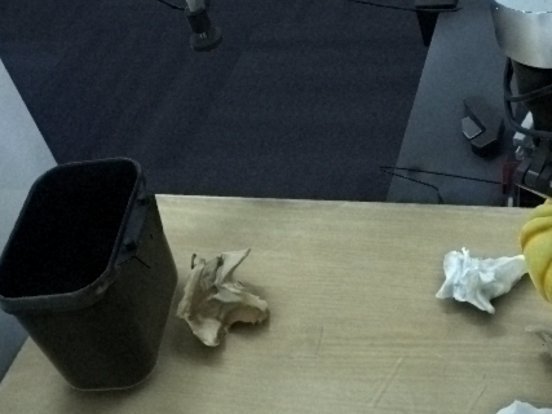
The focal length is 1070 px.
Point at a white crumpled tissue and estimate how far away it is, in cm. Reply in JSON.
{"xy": [481, 276], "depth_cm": 104.6}
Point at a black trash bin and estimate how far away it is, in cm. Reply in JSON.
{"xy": [84, 320], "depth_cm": 101.5}
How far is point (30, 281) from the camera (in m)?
1.089
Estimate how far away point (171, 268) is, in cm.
116.7
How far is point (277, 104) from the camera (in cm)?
279.8
